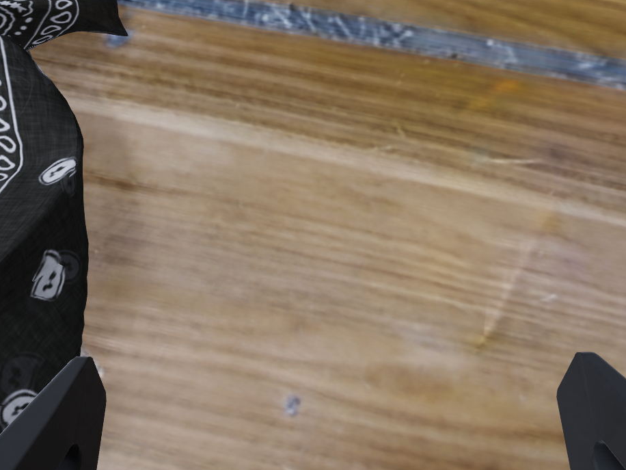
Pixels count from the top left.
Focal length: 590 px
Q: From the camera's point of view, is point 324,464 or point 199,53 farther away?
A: point 199,53
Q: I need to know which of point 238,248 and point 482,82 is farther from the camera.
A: point 482,82
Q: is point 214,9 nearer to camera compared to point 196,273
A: no
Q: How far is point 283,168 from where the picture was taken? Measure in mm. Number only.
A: 294
